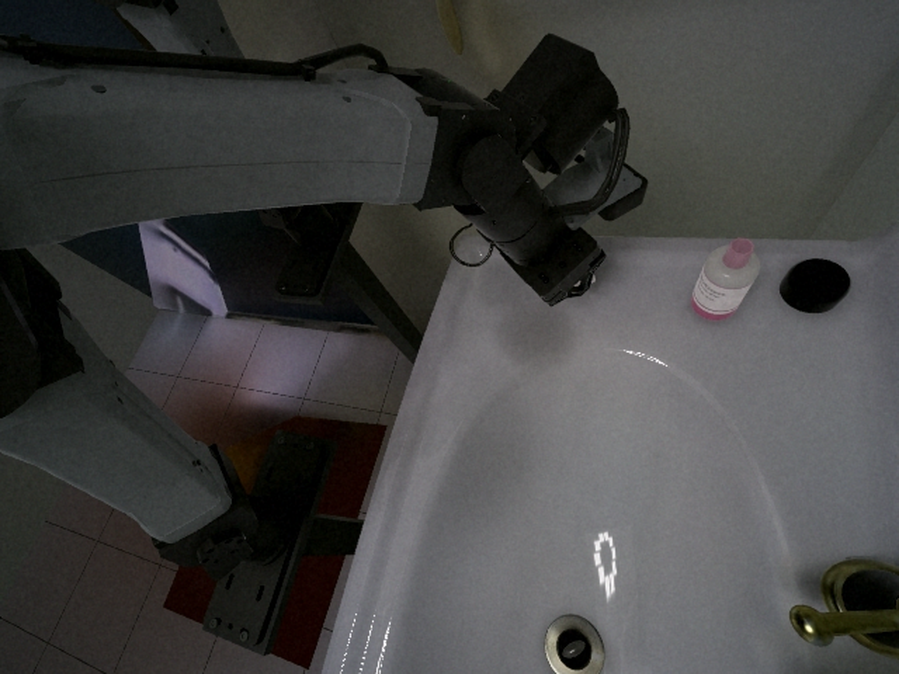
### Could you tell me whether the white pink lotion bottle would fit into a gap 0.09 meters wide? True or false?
true

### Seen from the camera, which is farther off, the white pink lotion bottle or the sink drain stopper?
sink drain stopper

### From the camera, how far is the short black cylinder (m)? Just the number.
0.44

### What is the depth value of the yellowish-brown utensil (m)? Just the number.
0.47

